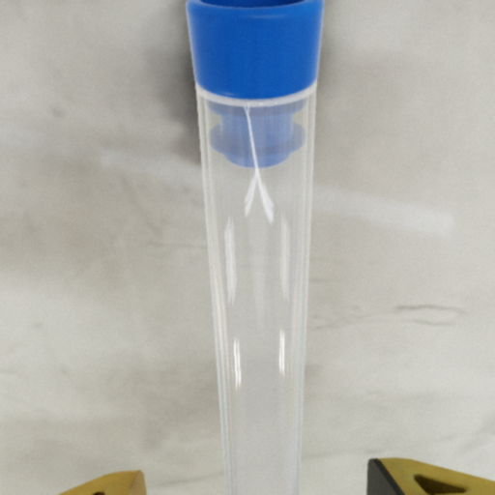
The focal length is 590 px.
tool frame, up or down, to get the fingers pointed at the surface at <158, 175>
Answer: The gripper should go up.
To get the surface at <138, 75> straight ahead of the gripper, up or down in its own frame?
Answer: It's up in the gripper's frame.
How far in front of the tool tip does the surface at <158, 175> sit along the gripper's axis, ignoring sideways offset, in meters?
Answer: It's 0.015 meters.
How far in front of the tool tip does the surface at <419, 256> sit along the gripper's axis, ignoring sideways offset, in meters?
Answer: It's 0.019 meters.
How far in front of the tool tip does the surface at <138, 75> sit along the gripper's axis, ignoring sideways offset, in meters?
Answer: It's 0.012 meters.
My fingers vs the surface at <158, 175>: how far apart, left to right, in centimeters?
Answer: Close to 1.5 centimeters left.
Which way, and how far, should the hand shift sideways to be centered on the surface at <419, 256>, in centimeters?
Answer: Best guess: 2.8 centimeters right.
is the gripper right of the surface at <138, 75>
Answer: yes
